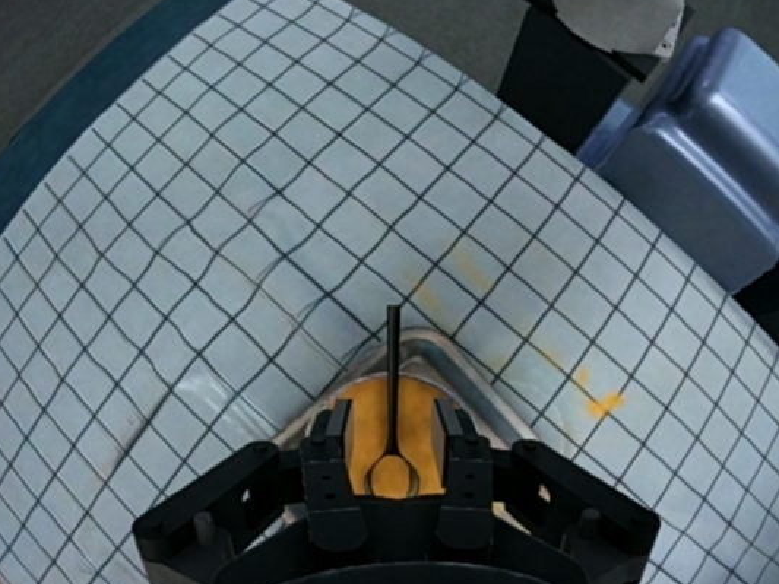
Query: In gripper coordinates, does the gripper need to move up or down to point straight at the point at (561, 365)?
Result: down
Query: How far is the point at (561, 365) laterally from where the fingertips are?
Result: 0.14m right
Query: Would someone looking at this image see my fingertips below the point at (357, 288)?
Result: yep
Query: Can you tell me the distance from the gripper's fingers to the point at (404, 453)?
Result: about 0.12m
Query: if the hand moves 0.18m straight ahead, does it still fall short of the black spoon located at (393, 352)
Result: nope
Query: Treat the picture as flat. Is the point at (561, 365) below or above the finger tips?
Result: above
